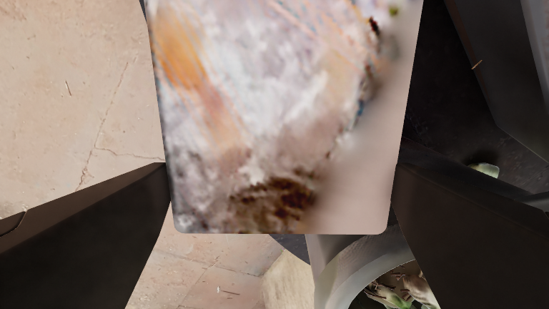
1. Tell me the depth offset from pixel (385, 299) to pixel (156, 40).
-4.5 inches
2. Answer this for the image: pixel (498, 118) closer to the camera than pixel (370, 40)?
no
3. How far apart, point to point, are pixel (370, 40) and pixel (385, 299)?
7.0 inches
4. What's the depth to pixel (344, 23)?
2.6 inches
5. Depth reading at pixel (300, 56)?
2.7 inches
